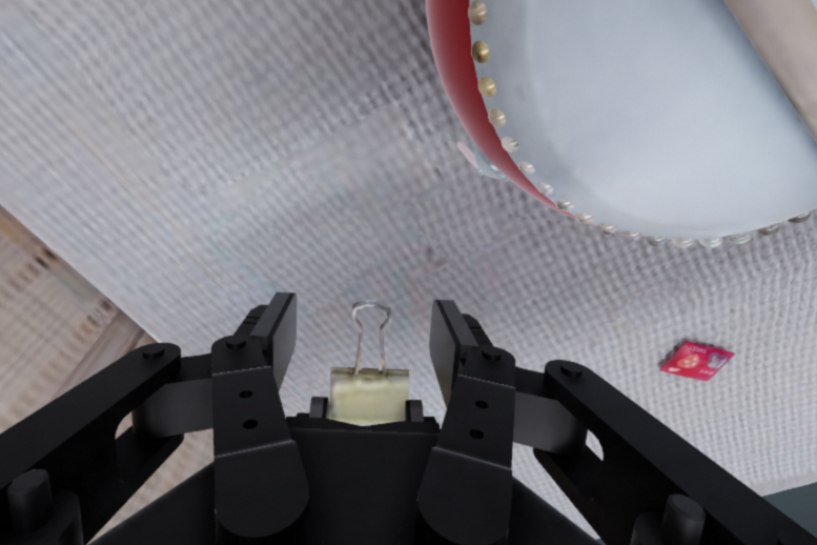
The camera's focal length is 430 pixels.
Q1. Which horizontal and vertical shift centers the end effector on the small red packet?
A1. right by 0.300 m and down by 0.141 m

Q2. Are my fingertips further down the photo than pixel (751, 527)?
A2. no

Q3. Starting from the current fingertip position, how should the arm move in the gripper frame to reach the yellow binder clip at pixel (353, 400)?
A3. left by 0.004 m, down by 0.038 m and forward by 0.012 m

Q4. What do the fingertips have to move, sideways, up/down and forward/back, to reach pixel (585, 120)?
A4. right by 0.081 m, up by 0.072 m and forward by 0.017 m

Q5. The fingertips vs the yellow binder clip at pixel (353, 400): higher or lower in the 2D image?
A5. higher

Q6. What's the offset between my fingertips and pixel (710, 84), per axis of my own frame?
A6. right by 0.122 m, up by 0.084 m and forward by 0.014 m

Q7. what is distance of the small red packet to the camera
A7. 0.395 m

